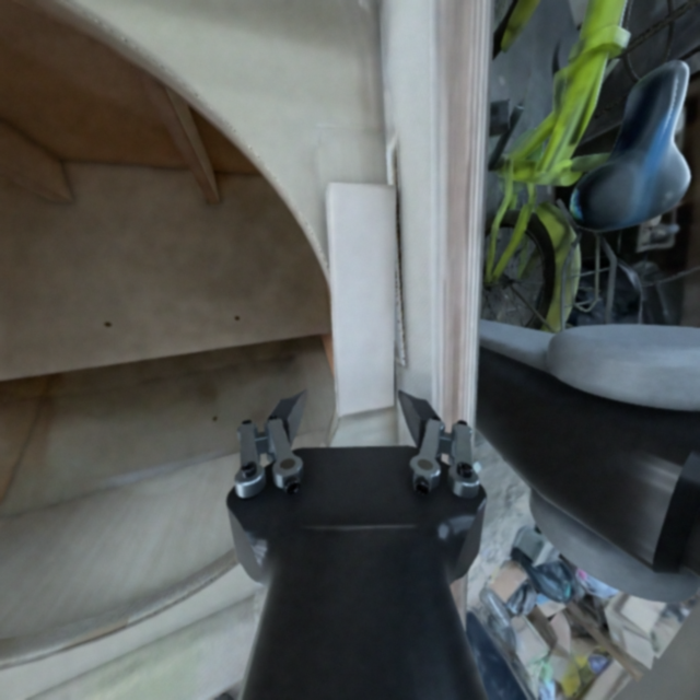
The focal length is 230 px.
(1) Gripper-frame vertical error to the point at column 336, row 428, in mm? Use a full sentence.
Solution: In the wrist view, the vertical jog that puts the tool tip in line with the point at column 336, row 428 is 41mm down.
(2) Do we move right or left to line up with the point at column 520, row 340? Use a full sentence.
Solution: With respect to the fingers, the point at column 520, row 340 is located on the right.
(3) Along the gripper frame's vertical axis, how far is the point at column 520, row 340 from where the gripper points, in mm? Use a full sentence.
Solution: Aligning the fingers with the point at column 520, row 340, as seen in the wrist camera, takes a vertical move of 10mm up.
